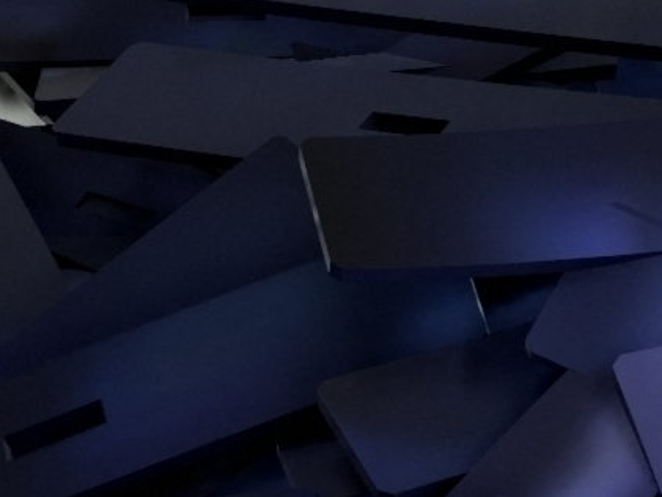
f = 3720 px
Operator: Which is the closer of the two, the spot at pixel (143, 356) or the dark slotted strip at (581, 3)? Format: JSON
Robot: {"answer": "spot at pixel (143, 356)"}
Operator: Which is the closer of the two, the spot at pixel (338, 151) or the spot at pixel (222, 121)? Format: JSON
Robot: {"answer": "spot at pixel (338, 151)"}
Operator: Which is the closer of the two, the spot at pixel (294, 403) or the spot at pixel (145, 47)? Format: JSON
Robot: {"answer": "spot at pixel (294, 403)"}
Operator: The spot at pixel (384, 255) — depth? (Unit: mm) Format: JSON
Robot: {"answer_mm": 382}
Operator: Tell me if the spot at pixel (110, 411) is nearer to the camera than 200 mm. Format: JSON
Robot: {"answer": false}
